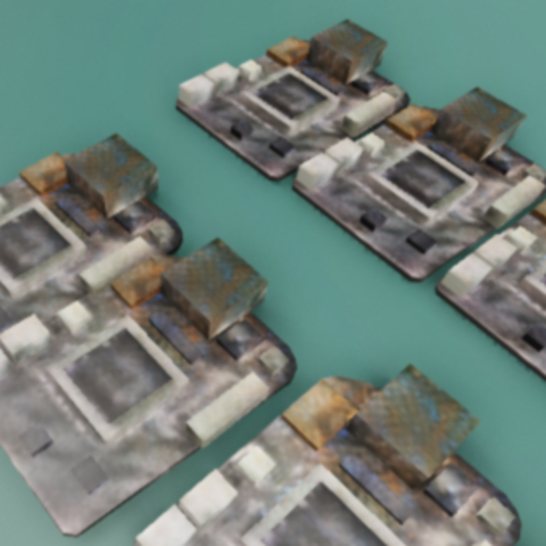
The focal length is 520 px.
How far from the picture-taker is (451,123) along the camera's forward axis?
0.465 ft

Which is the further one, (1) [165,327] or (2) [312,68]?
(2) [312,68]

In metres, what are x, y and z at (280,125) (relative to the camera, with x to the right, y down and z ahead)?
(0.001, -0.035, 0.139)

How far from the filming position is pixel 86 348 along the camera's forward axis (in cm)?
8.9

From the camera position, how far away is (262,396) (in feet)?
0.290

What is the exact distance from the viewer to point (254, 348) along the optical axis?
0.097 m

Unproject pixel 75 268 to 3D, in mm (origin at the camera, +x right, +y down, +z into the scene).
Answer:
(-40, -1, 103)

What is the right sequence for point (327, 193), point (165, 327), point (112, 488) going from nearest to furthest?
point (112, 488) → point (165, 327) → point (327, 193)

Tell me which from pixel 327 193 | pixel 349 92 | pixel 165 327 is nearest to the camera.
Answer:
pixel 165 327

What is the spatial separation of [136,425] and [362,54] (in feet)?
0.380

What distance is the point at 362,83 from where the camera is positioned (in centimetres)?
15.4

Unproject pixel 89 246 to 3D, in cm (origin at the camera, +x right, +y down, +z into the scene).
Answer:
(-3.9, -0.5, 10.7)

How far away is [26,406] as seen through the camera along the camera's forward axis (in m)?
0.083

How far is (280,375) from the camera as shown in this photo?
94mm

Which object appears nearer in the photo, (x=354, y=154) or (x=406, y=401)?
(x=406, y=401)

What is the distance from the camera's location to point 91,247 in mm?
107

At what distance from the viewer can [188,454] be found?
8.2 centimetres

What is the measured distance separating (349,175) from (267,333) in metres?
0.050

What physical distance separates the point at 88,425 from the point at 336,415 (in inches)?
1.68

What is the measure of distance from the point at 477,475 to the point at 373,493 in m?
0.018

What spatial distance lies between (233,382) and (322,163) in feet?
0.192

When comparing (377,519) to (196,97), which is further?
(196,97)
